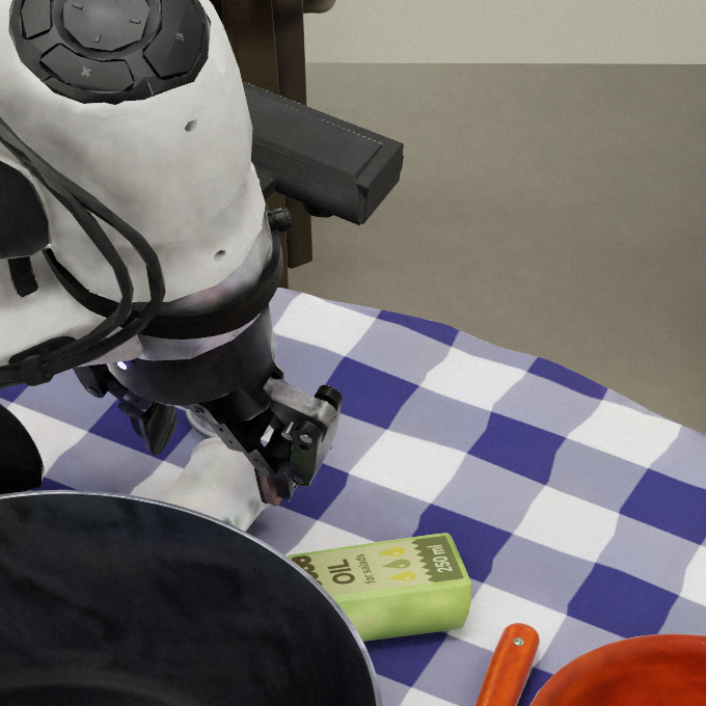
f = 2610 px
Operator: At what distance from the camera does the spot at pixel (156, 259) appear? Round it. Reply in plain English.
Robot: The spot at pixel (156, 259) has a depth from the camera of 1.0 m.
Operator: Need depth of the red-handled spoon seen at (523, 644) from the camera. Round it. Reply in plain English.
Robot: The range from the camera to the red-handled spoon seen at (523, 644) is 1.2 m.
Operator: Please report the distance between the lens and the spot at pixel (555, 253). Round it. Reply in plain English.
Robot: Along the camera's viewing axis, the spot at pixel (555, 253) is 2.8 m out.
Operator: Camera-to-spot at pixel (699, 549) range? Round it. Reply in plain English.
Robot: As far as I can tell, the spot at pixel (699, 549) is 1.3 m from the camera.
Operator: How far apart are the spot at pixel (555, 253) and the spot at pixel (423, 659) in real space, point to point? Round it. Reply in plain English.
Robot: From the spot at pixel (555, 253) to the spot at pixel (423, 659) it is 1.6 m.
